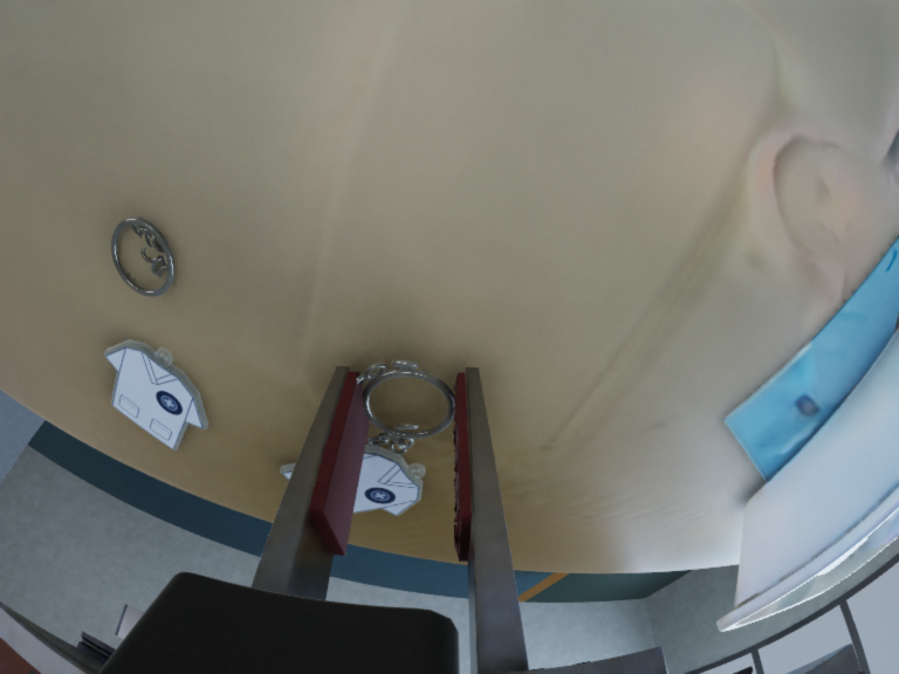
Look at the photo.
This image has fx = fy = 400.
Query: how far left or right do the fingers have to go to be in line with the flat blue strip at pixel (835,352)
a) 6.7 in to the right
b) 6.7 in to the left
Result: a)
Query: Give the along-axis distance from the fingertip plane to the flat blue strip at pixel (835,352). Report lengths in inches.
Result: 0.2 in
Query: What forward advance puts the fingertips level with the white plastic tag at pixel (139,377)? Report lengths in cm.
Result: 0.7 cm
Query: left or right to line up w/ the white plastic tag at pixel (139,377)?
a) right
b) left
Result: b)
